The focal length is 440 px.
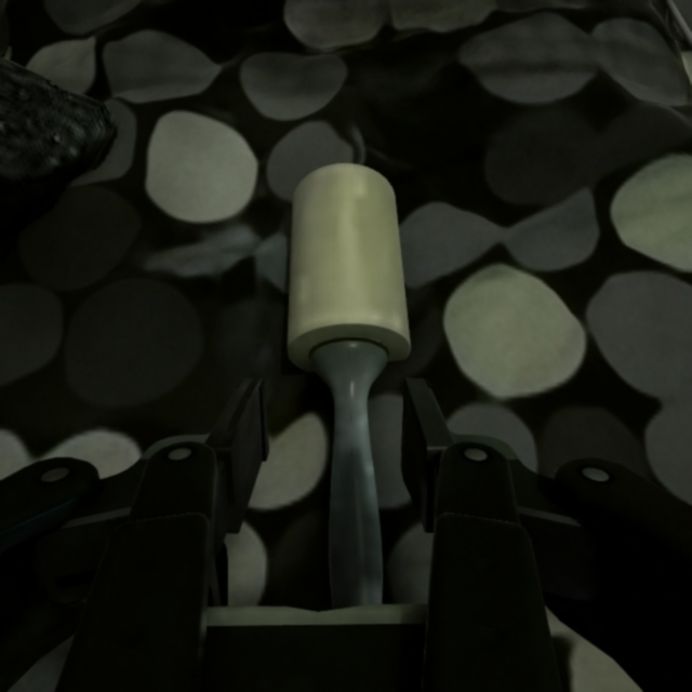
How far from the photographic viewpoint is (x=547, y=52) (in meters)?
0.327

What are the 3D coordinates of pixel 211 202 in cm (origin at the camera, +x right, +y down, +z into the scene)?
(-9.1, -9.7, 29.9)

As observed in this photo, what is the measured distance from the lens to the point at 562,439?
0.730 feet

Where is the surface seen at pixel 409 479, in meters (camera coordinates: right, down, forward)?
(0.015, 0.032, 0.108)

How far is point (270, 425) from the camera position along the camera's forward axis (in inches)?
9.27

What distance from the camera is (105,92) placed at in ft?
1.109

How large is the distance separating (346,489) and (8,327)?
0.208 metres

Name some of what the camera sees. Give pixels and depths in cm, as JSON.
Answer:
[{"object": "white lint roller", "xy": [333, 220], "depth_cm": 22.1}]

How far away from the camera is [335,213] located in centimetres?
22.3

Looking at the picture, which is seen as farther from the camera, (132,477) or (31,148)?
(31,148)

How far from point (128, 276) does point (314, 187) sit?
0.392ft

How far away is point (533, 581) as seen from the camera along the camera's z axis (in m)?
0.048

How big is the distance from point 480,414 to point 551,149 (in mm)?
210

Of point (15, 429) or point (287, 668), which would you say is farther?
point (15, 429)

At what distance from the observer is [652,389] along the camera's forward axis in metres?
0.229

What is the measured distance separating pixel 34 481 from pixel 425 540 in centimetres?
16.9

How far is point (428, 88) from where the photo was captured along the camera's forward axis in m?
0.350

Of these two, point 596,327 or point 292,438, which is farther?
point 596,327
